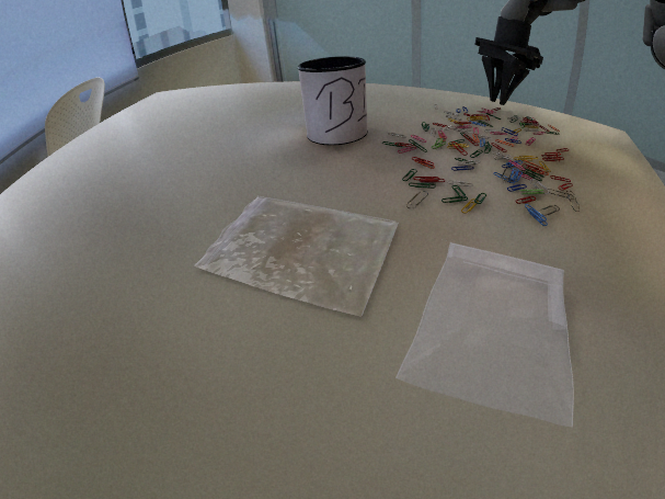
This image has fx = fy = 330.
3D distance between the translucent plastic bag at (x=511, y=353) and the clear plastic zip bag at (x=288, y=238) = 18.8 centimeters.
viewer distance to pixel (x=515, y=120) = 42.8 centimeters.
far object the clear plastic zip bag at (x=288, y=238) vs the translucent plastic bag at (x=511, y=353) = The clear plastic zip bag.
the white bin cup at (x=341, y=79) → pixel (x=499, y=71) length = 31.2 centimeters.
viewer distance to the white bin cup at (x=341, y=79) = 33.5 centimeters.
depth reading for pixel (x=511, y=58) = 37.8 centimeters.
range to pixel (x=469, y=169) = 32.4 centimeters.
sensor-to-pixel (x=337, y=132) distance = 37.9 centimeters.
